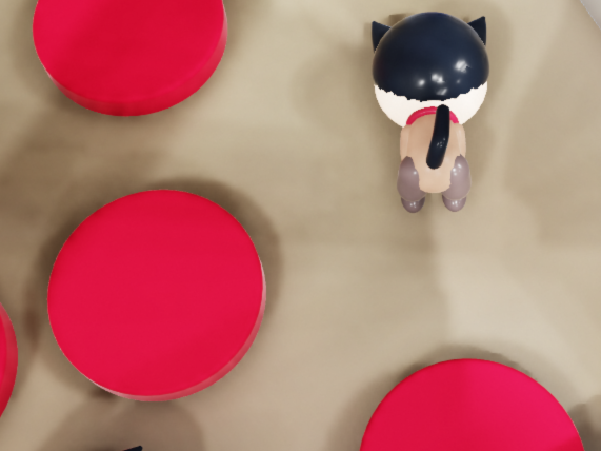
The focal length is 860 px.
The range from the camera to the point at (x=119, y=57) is 20.3 centimetres.
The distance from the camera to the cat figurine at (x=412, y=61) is 18.1 centimetres.
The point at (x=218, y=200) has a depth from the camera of 19.6 centimetres.
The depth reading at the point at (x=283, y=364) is 18.2 centimetres.
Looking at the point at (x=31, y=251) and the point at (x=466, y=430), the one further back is the point at (x=31, y=251).
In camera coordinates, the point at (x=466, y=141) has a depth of 19.8 centimetres.
